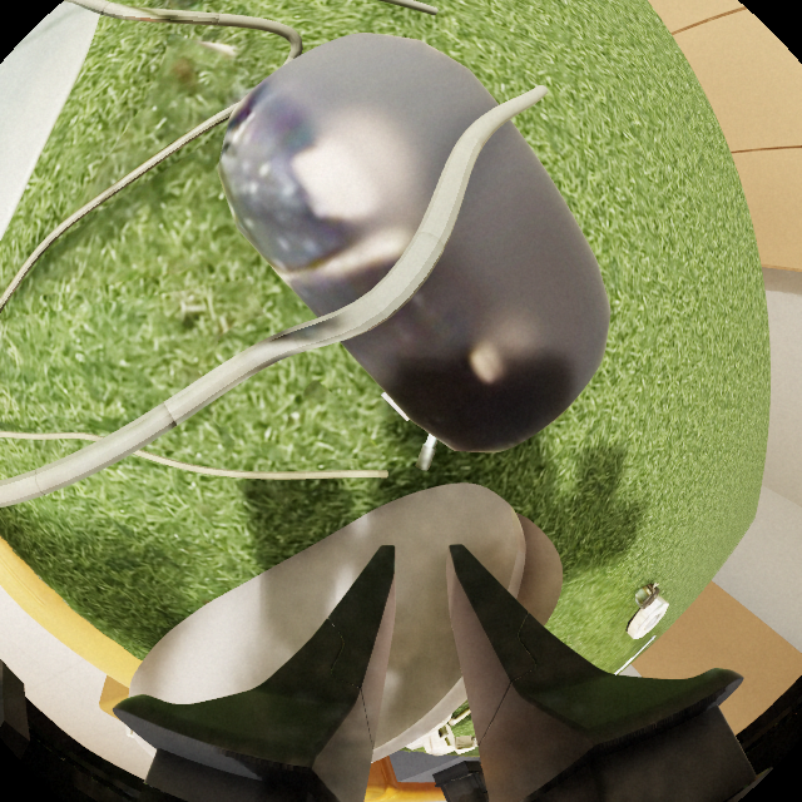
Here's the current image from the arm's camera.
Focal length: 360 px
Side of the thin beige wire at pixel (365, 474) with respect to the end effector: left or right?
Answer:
Left.
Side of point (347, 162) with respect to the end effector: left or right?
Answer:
Left.
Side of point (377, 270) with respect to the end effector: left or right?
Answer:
Left.
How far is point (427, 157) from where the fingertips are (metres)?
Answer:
0.112 m.
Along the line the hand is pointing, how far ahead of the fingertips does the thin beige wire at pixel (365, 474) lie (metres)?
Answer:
0.053 m.
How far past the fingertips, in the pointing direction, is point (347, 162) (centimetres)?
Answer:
1.4 cm.
